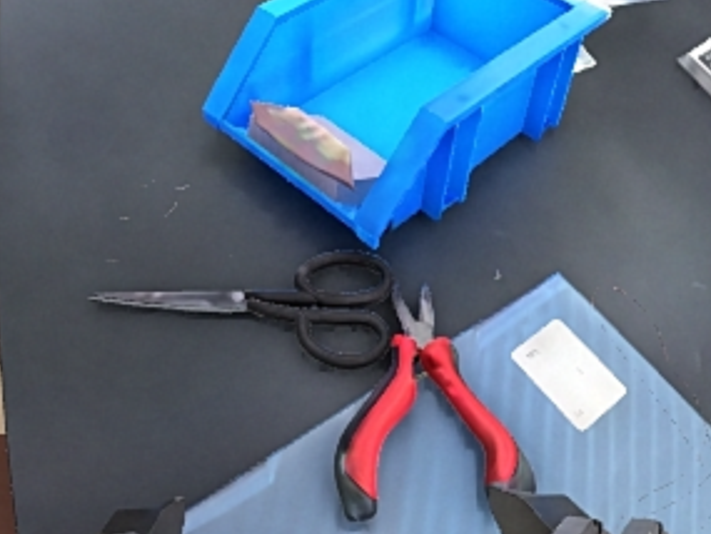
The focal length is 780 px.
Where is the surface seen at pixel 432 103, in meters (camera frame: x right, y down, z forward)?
(0.035, -0.074, 0.348)

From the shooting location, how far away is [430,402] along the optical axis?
337 millimetres

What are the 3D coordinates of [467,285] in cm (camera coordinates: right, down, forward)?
(5.5, 0.9, 38.0)

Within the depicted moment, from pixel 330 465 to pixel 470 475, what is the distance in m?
0.059

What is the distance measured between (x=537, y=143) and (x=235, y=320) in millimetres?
207

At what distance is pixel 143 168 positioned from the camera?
419 millimetres

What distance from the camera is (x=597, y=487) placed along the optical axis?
12.45 inches

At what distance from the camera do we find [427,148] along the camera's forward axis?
1.132 feet

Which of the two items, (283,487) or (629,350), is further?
(629,350)

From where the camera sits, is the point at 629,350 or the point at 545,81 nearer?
the point at 629,350

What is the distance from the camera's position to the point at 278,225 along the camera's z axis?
39.7 cm

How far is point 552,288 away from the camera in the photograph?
37.7 centimetres

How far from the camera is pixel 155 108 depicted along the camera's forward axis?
0.450 m

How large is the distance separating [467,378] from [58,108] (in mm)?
293

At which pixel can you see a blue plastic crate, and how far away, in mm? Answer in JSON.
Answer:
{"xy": [367, 33], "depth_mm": 453}

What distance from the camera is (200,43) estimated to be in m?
0.490

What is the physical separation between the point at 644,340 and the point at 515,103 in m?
0.145
